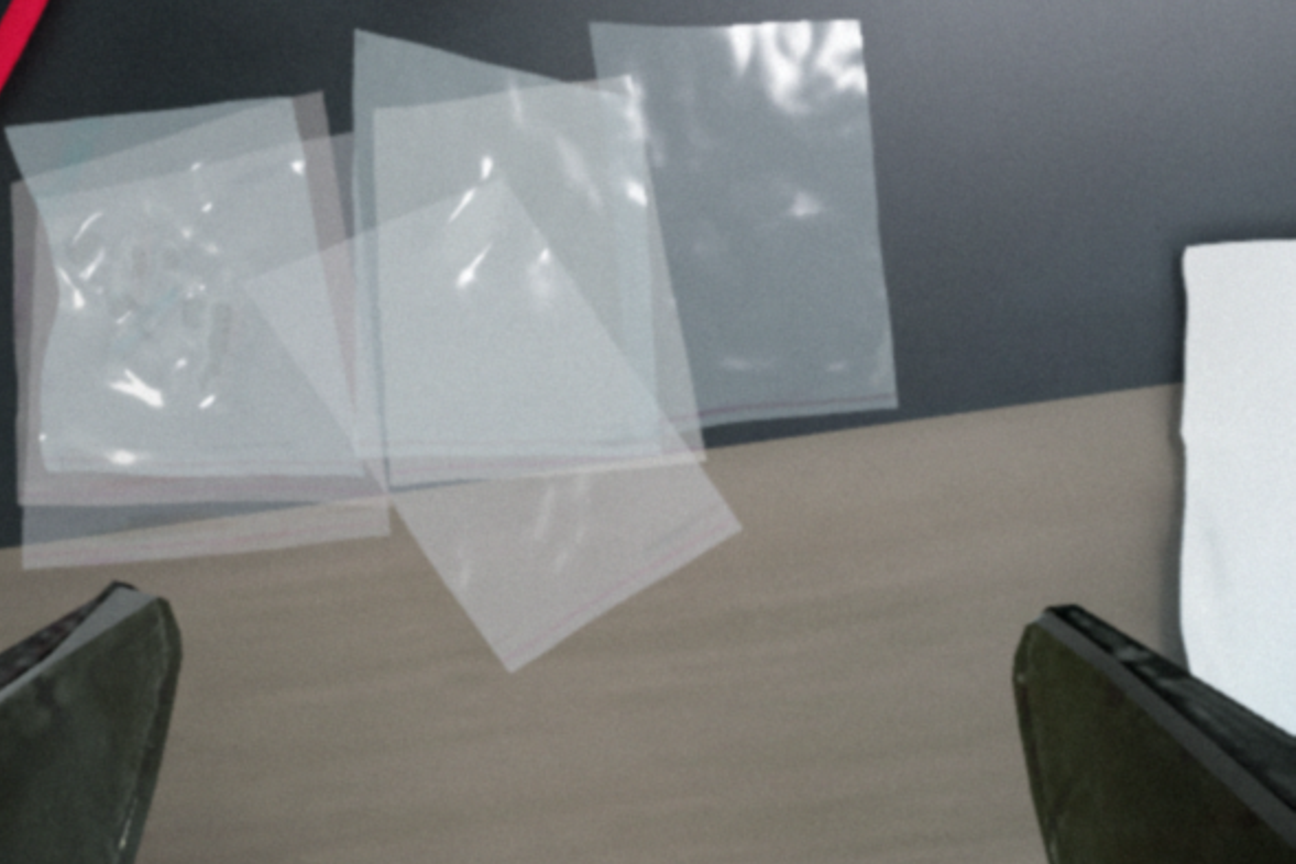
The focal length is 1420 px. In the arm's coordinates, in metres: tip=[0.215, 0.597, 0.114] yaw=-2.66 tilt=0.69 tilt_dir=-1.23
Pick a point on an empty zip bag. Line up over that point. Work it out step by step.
Empty zip bag: pixel (443, 324)
Where the gripper would land: (503, 325)
Error right in the image ≈ -0.015 m
Error up in the image ≈ 0.001 m
Image right, in the arm's axes = (cos(yaw), sin(yaw)) = (cos(-2.66), sin(-2.66)) = (-0.886, -0.463)
Image up, in the arm's axes = (-sin(yaw), cos(yaw)) = (0.463, -0.886)
Move = error right × image right + error up × image up = -0.015 × (-0.886, -0.463) + 0.001 × (0.463, -0.886) = (0.014, 0.006) m
New position = tip + move = (0.215, 0.597) + (0.014, 0.006) = (0.229, 0.603) m
Length of the move = √(0.014² + 0.006²) = 0.015 m
Lined up before moving (within 0.02 m)? 0.015 < 0.02, so yes
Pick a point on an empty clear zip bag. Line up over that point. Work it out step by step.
Empty clear zip bag: pixel (306, 519)
Where the gripper would land: (503, 325)
Error right in the image ≈ -0.048 m
Error up in the image ≈ -0.049 m
Image right, in the arm's axes = (cos(yaw), sin(yaw)) = (cos(-2.66), sin(-2.66)) = (-0.886, -0.463)
Image up, in the arm's axes = (-sin(yaw), cos(yaw)) = (0.463, -0.886)
Move = error right × image right + error up × image up = -0.048 × (-0.886, -0.463) + (-0.049) × (0.463, -0.886) = (0.020, 0.066) m
New position = tip + move = (0.215, 0.597) + (0.020, 0.066) = (0.235, 0.663) m
Length of the move = √(0.020² + 0.066²) = 0.069 m
Lined up before moving (within 0.02 m)? 0.069 ≥ 0.02, so no
